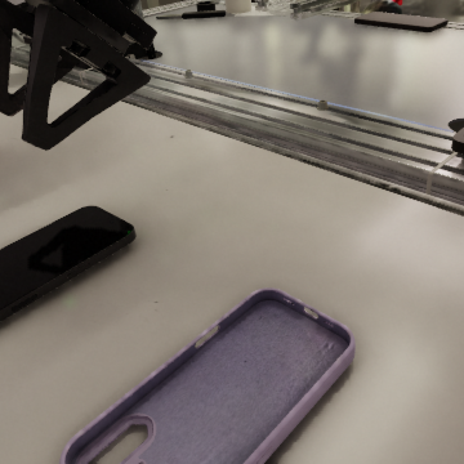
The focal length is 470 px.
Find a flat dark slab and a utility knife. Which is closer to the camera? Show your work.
Flat dark slab: at (397, 23), depth ≈ 87.7 cm
Utility knife: at (197, 13), depth ≈ 105.3 cm
Comparison: 87.7 < 105.3
Answer: flat dark slab
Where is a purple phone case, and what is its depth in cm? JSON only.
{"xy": [230, 423], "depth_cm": 23.7}
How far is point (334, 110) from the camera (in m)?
0.554
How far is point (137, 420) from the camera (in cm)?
24.2
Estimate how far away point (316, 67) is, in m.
0.713
